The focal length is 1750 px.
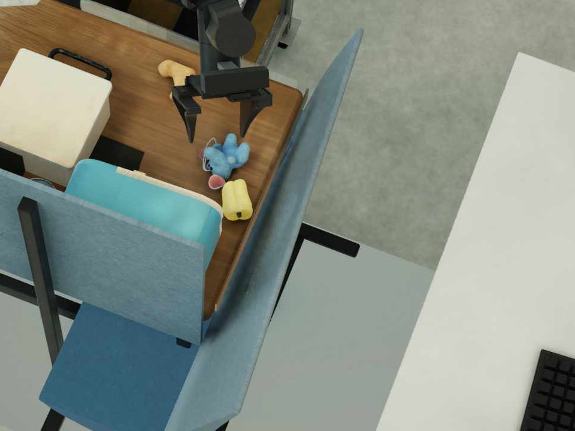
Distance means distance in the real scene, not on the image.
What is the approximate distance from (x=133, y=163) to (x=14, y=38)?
0.916 feet

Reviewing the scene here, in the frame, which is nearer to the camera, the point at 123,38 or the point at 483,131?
the point at 123,38

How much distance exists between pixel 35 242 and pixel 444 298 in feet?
1.914

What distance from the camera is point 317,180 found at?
3.345 m

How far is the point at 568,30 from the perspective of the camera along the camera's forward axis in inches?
137.88

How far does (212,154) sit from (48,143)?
0.242 m

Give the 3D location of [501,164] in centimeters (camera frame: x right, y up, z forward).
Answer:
(31.7, 7.5, 258.5)

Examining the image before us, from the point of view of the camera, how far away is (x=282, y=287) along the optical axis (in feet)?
10.666

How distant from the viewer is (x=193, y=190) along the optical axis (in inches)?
102.61

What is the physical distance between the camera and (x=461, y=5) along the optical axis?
351.0 cm

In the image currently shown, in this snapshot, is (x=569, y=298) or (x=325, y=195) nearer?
(x=569, y=298)

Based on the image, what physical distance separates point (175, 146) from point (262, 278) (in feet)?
0.897

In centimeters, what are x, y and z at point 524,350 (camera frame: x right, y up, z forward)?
(33.6, -19.1, 247.6)

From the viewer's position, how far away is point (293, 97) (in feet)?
8.773

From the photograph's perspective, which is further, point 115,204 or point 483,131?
point 483,131

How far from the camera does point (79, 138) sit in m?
2.517

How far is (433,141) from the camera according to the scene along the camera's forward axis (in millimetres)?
3391
